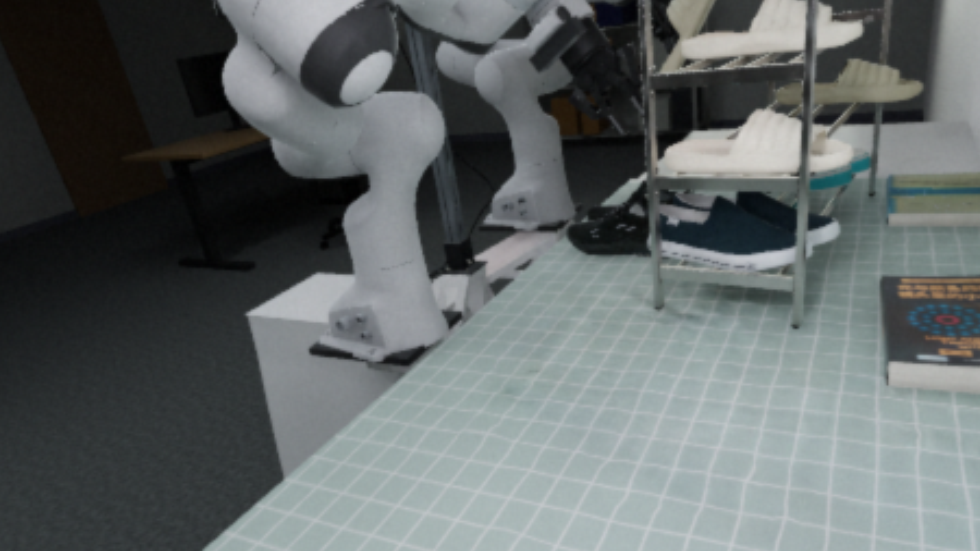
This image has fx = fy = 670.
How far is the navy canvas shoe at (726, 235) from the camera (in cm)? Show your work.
Real size ≈ 10.6 cm
Opposite edges: (721, 269), (732, 202)
Size in the image = sqrt((732 - 721)^2 + (269 - 202)^2) = 68 px
Distance = focal length * real size / size in the image = 670 * 10.6 / 68 = 104.4 cm
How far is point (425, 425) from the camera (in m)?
0.886
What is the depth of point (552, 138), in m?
1.491
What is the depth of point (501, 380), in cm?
96.5
